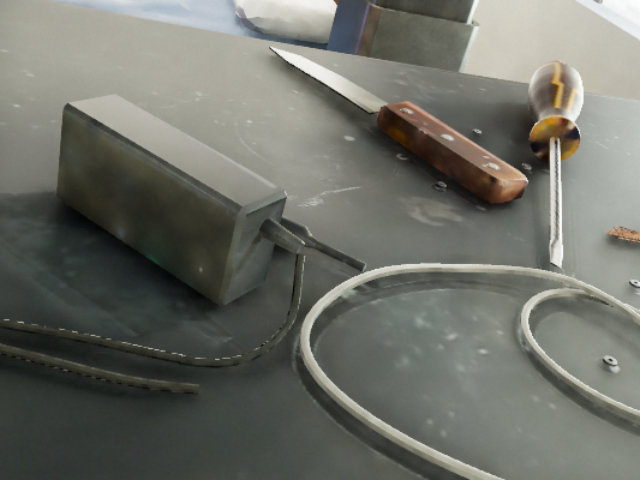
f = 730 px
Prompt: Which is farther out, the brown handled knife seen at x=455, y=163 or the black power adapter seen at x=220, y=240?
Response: The brown handled knife.

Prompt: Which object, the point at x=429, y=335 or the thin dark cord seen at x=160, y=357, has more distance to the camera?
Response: The point at x=429, y=335.

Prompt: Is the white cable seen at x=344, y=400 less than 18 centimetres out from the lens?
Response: No.

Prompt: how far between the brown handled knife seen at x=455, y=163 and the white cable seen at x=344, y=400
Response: 21.3 centimetres.

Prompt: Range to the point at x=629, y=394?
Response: 28.4 centimetres.

